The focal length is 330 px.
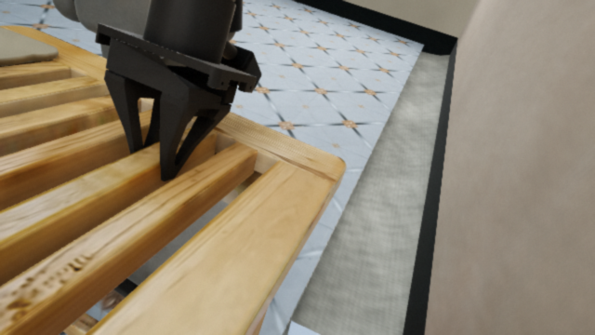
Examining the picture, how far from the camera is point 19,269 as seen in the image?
0.178m

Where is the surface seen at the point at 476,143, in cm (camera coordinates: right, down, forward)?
(54.4, -7.2, 100.8)

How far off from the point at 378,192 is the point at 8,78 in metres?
1.312

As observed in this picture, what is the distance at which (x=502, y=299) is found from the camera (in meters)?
0.501

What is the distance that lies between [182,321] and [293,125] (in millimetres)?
1489

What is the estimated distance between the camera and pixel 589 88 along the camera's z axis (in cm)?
52.1

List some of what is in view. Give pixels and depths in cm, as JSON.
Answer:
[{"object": "beige cloth", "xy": [10, 41], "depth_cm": 35.9}]

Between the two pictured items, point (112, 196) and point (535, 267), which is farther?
point (535, 267)

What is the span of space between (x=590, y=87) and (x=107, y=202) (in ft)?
2.212

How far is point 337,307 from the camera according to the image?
97.8 centimetres

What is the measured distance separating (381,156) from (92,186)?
1.575 metres

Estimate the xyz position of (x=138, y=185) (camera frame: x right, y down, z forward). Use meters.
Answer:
(-0.117, 0.013, 0.243)

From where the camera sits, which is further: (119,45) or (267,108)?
(267,108)

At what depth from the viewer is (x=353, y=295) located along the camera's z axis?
3.334ft

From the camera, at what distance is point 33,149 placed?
0.761 ft

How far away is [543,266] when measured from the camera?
441mm

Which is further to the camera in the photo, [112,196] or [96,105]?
[96,105]

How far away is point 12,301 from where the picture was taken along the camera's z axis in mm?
143
